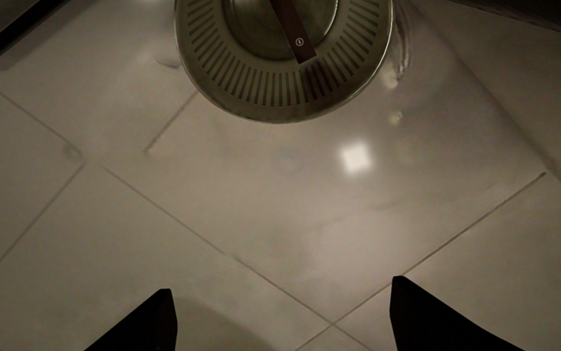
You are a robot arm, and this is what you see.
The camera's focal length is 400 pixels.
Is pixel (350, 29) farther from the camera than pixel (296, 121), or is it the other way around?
Pixel (350, 29) is the farther one.
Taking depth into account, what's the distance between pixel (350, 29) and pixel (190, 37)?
Around 8.8 inches, point to point.
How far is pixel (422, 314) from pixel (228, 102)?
They're about 14.4 inches apart.
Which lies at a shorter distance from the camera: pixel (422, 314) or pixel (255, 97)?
Pixel (422, 314), it seems.
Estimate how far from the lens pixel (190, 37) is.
Roughly 16.6 inches.
